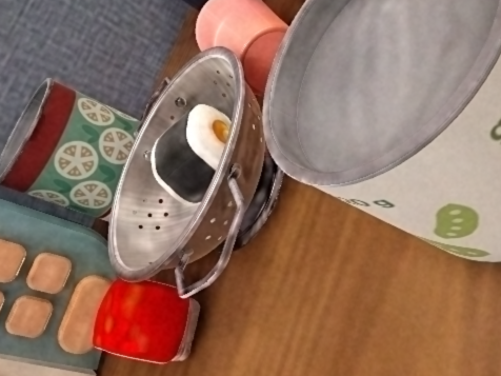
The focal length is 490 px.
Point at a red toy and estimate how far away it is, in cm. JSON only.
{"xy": [142, 321], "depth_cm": 18.5}
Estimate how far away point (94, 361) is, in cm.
24.4
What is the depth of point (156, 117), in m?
0.236
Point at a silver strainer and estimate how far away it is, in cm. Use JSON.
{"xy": [247, 200], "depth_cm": 17.7}
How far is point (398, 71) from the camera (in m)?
0.103
